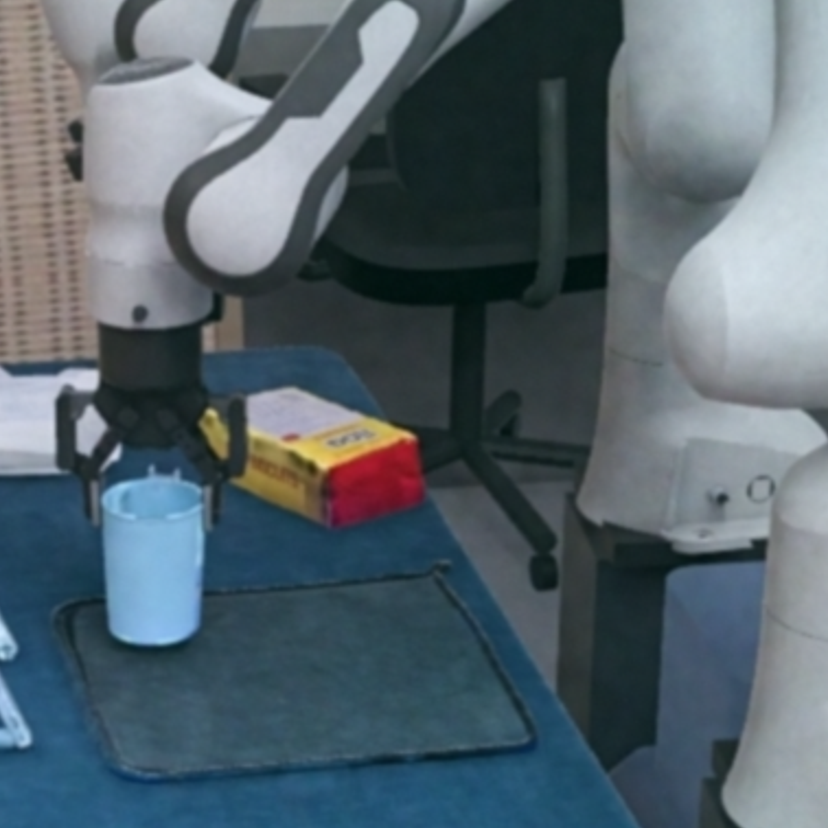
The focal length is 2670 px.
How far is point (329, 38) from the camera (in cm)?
167.8
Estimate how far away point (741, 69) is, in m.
1.935
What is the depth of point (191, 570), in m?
1.929
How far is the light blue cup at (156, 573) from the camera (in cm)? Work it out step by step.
Real span ≈ 13.7 cm
Opposite edges: (150, 468), (160, 643)
Span in the image = √((160 − 150)² + (643 − 468)²) = 175 px
Depth = focal length × real span / span in the image = 2670 × 13.7 / 175 = 209.0 cm
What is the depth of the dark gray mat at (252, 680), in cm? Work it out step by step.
Real span ≈ 31.0 cm
Opposite edges: (77, 699), (497, 655)
Span in the image = √((497 − 77)² + (699 − 655)²) = 422 px
Depth = focal length × real span / span in the image = 2670 × 31.0 / 422 = 196.1 cm
